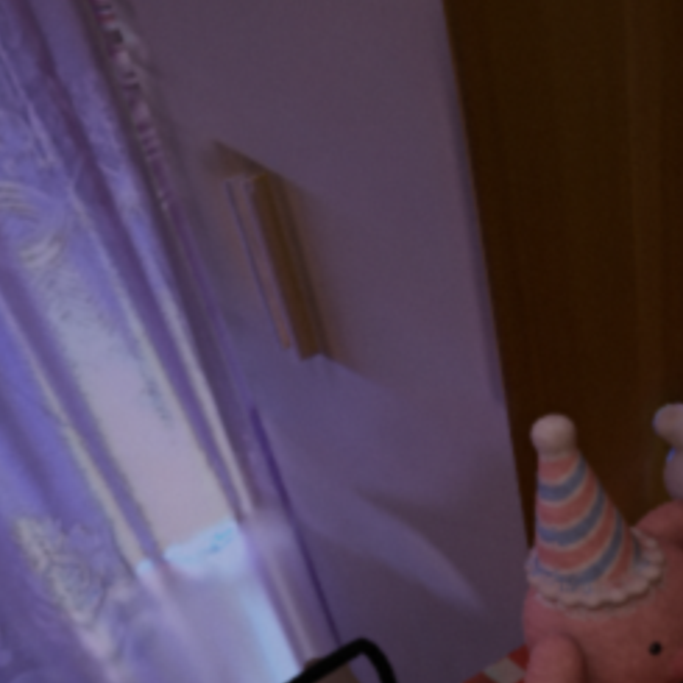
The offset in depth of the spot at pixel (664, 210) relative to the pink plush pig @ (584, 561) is 3 inches.
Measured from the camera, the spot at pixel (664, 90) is 20 inches away.
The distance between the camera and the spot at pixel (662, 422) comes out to 22 inches.
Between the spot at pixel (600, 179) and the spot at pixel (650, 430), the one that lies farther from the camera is the spot at pixel (650, 430).
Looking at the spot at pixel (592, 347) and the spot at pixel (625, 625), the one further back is the spot at pixel (592, 347).
